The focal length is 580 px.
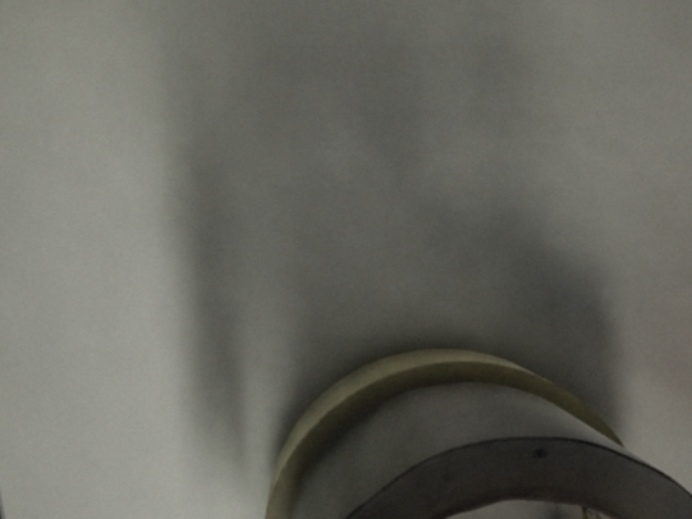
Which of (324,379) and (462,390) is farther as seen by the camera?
(324,379)

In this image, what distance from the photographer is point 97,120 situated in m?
0.18

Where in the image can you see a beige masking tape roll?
(395,376)

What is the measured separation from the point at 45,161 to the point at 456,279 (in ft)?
0.46

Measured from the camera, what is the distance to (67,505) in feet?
0.60

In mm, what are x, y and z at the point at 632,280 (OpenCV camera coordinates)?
(94, 7, 195)

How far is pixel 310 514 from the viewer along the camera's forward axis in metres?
0.14

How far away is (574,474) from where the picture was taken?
11.8 cm

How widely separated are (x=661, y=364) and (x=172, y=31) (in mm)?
194

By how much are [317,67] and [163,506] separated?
153mm

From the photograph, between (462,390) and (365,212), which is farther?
(365,212)

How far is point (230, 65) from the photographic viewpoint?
185 mm

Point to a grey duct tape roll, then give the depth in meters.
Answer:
[522, 450], 0.117 meters

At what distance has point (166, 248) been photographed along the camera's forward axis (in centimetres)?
18.4

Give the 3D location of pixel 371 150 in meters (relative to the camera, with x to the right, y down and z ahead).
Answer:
(0.008, -0.035, 0.189)

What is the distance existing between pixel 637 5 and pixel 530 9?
0.114ft

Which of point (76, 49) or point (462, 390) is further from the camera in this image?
point (76, 49)

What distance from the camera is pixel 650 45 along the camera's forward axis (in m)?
0.20

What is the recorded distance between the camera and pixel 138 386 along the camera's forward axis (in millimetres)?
184
